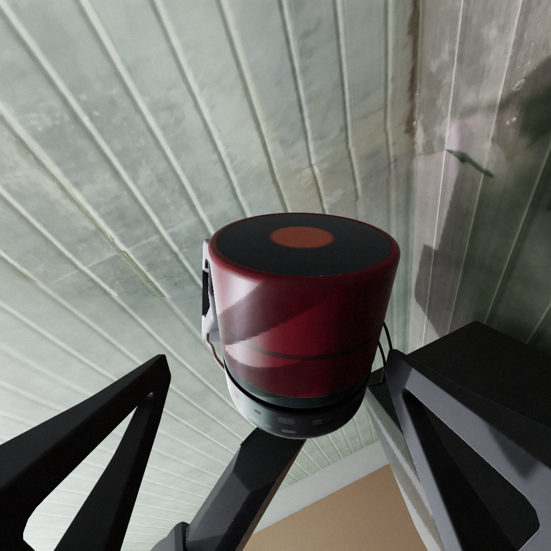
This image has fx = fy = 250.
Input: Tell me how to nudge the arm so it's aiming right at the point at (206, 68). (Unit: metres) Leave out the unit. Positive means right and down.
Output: (-0.08, -0.17)
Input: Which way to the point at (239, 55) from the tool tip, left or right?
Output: left
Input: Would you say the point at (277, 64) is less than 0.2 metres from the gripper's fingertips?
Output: Nope
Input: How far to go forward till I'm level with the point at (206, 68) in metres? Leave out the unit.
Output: 0.28
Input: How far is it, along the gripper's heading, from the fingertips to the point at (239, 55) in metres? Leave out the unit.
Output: 0.29
